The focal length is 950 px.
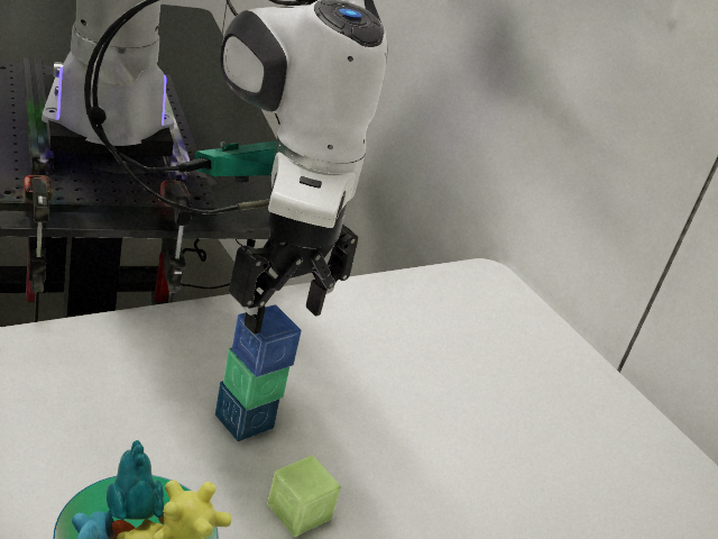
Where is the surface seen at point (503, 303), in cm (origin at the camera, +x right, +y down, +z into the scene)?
(23.1, 5.5, 151.4)

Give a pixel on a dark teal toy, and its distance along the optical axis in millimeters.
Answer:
(139,499), 895 millimeters

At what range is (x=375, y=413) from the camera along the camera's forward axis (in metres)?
1.227

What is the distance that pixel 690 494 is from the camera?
1230 mm

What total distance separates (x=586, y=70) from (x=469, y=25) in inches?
11.39

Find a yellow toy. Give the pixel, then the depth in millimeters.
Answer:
[185, 509], 885 millimeters

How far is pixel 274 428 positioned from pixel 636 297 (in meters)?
0.576

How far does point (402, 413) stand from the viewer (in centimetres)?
123.9

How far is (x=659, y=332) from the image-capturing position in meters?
1.355

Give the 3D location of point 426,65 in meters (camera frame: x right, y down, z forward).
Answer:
(0.125, -0.376, 1.745)

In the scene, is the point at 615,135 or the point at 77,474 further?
the point at 615,135

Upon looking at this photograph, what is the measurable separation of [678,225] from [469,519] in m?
0.510

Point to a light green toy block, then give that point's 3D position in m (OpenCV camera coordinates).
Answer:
(300, 512), at (-0.063, 0.259, 1.009)

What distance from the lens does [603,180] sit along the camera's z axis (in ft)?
4.630

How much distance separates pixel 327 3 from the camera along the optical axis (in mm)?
854

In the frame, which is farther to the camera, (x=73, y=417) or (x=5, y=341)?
(x=5, y=341)

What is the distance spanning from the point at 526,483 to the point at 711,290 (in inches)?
14.46

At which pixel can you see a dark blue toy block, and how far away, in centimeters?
(264, 420), 114.2 centimeters

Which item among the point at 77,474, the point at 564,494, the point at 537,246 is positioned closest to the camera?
the point at 77,474

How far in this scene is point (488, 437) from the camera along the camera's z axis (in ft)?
4.060

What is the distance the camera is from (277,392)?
44.16 inches
